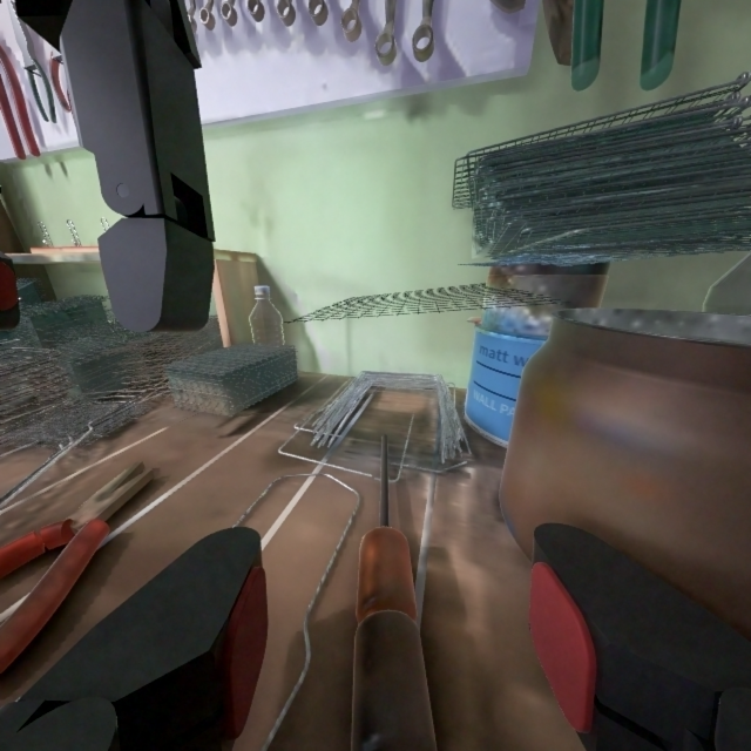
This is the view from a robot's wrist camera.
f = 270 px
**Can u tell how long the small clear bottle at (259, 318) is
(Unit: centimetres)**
6.8 cm

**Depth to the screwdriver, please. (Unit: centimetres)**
8.0 cm

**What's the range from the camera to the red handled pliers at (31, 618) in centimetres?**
11.8 cm

